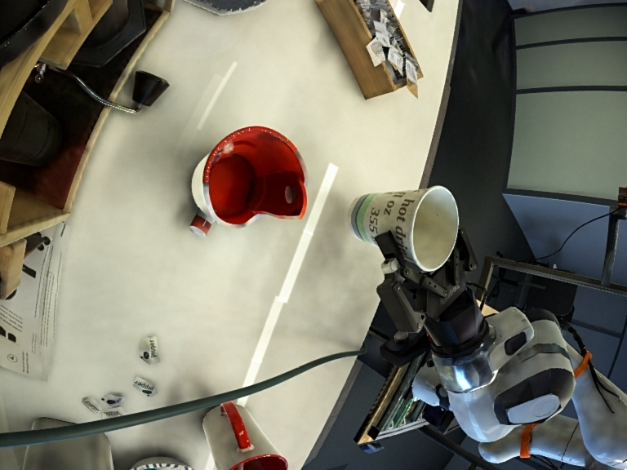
distance from camera to the black grinder crank at (147,91): 0.213 meters
farther from viewpoint point (455,336) vs point (145,87): point (455,336)
viewer distance to the paper cup at (403,210): 0.264 meters
extra depth of point (403,150) over point (131,434): 0.190 meters
